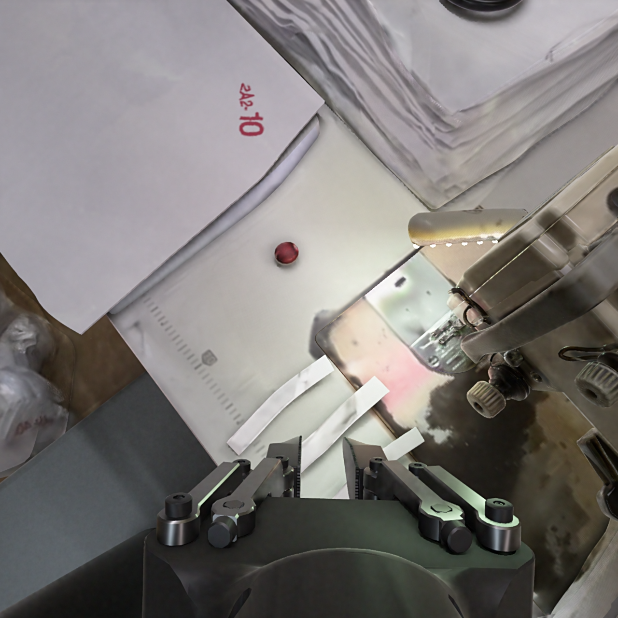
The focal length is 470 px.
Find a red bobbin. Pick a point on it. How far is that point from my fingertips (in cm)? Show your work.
Where the fingertips would meet: pixel (322, 442), depth ≈ 22.8 cm
Red bobbin: pixel (291, 252), depth ≈ 38.6 cm
Ahead = object depth − fingertip depth = 38.6 − 22.8 = 15.8 cm
Right of the fingertips ≈ -2.1 cm
Down from the fingertips ≈ -11.1 cm
Straight-line distance = √(ahead² + right² + down²) = √(15.8² + (-2.1)² + (-11.1)²) = 19.4 cm
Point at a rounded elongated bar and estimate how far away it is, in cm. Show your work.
Pixel: (478, 230)
Edges: (467, 210), (469, 242)
Size in the image = √((469 − 467)² + (242 − 210)²) = 32 px
True size ≈ 2.1 cm
Distance from the camera = focal length × true size ÷ size in the image = 470 × 2.1 ÷ 32 = 30.8 cm
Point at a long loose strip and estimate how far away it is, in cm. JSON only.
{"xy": [314, 442], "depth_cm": 35.0}
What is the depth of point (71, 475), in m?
0.804
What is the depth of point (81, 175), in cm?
39.2
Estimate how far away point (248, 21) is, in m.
0.452
